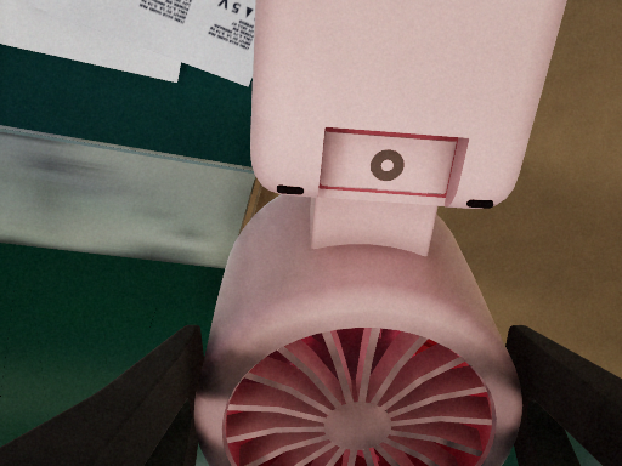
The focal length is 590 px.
The distance separating the white belt side rail located at column 94, row 205 and the white label sheets located at column 16, row 17 is roughly three inches.
The image puts the white belt side rail located at column 94, row 205 at a depth of ten inches.
Between the white label sheets located at column 16, row 17 and the point at column 484, row 319, the one lying at greater depth is the white label sheets located at column 16, row 17.
The point at column 334, row 18 and the point at column 254, row 453 differ in depth, and the closer of them is the point at column 334, row 18.
Measured in 3D, the distance from the point at column 261, row 15 to the point at column 254, row 453 is three inches.
The distance from the camera to the point at column 608, row 314 is twelve inches.
Comparing the point at column 263, row 226 with the point at column 261, row 15, the object at greater depth is the point at column 263, row 226.
In camera coordinates, the point at column 471, row 52 has a depth of three inches.
